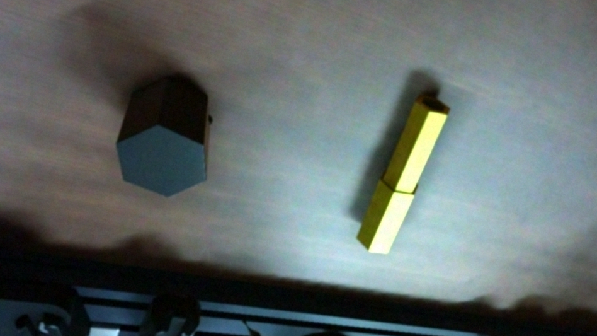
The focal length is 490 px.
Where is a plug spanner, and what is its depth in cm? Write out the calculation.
Pixel: (379, 220)
Edge pixels: (368, 250), (437, 98)
Span in the image = √((437 − 368)² + (250 − 98)²) = 167 px
Actual span ≈ 8.7 cm
Depth = focal length × actual span / span in the image = 490 × 8.7 / 167 = 25.5 cm
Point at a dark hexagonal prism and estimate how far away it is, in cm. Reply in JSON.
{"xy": [162, 133], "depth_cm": 17.4}
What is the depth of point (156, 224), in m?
0.248
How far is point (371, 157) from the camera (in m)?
0.247
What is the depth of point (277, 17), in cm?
19.2
